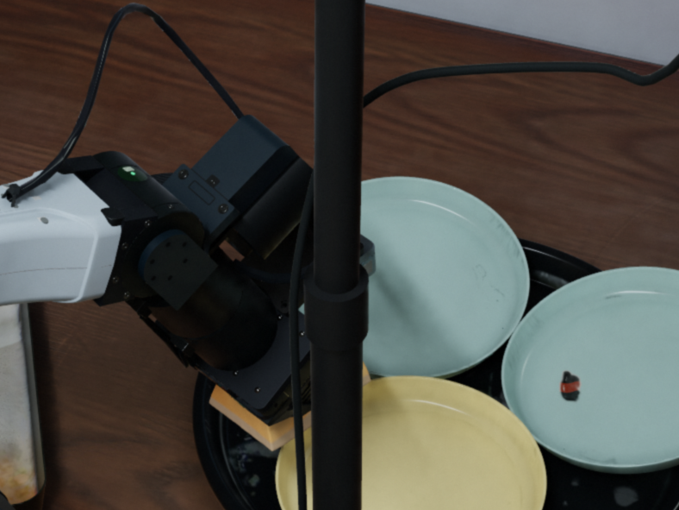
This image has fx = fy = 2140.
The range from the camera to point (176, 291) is 1.21 m.
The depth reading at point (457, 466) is 1.50 m.
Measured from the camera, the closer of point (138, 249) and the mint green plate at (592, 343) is point (138, 249).
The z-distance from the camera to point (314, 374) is 1.01 m.
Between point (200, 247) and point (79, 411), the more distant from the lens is point (79, 411).
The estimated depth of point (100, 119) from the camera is 1.78 m.
